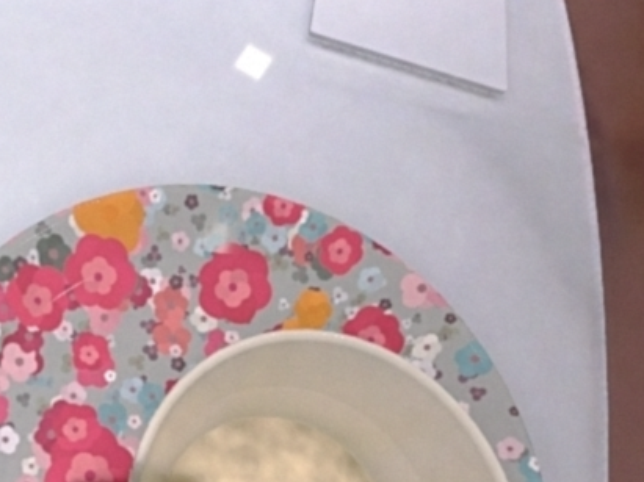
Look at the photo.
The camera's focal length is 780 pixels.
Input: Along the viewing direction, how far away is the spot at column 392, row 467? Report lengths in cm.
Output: 25.2 cm.
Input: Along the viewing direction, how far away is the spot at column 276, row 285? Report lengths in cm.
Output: 28.8 cm.
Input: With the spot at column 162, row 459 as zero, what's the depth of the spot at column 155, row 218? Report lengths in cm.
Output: 5.2 cm.
